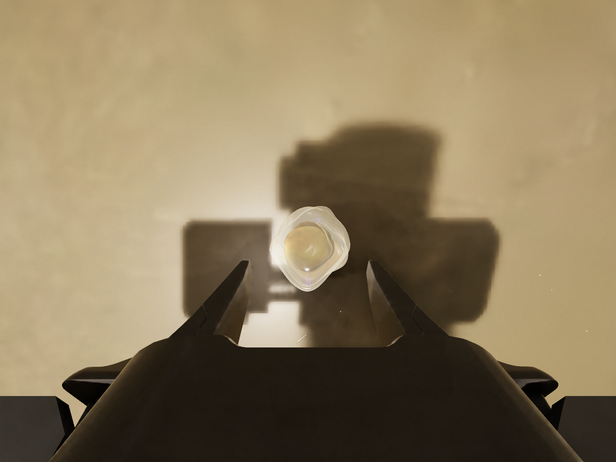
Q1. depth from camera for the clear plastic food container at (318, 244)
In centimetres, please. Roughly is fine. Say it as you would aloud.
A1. fourteen centimetres

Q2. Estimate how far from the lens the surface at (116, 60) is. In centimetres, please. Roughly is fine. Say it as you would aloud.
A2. sixteen centimetres

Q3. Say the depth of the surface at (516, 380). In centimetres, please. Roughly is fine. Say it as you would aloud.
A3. seven centimetres

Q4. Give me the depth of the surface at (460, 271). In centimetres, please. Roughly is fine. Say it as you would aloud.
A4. eighteen centimetres

